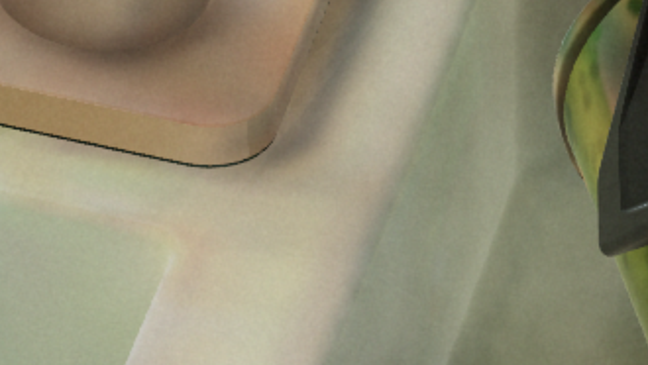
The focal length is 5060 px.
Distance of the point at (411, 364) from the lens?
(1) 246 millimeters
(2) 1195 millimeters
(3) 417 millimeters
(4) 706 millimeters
4

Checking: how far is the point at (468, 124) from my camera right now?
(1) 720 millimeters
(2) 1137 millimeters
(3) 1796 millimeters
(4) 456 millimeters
1

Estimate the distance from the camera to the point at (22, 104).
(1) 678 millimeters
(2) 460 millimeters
1

